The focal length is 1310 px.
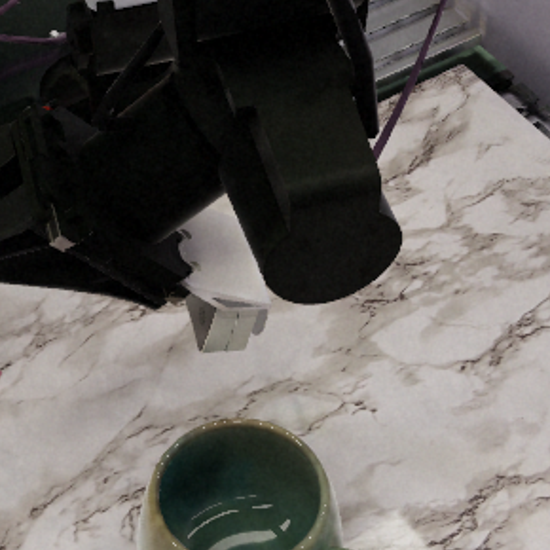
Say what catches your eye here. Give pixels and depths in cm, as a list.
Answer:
- green cup (266, 549): 73.8 cm

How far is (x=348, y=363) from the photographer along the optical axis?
32.80 inches

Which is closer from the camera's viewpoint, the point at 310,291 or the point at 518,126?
the point at 310,291

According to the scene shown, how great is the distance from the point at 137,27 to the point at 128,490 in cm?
28.8

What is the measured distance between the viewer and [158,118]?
1.833ft

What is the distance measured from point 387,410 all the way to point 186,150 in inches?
12.12

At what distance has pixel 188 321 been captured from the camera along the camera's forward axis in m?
0.85

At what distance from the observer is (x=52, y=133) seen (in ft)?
1.92

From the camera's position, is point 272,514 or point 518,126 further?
point 518,126

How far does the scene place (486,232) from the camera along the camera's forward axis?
90.6 cm

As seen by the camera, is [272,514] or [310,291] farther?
[272,514]

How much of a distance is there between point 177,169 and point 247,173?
0.05 m

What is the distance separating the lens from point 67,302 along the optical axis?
2.822 feet

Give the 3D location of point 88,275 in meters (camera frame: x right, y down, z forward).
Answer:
(-0.087, 0.000, 0.605)

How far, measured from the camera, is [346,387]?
82.1 cm

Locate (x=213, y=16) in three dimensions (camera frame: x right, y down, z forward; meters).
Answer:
(-0.023, -0.097, 0.492)

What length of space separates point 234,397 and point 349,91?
1.124ft

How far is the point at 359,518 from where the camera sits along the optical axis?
0.76m
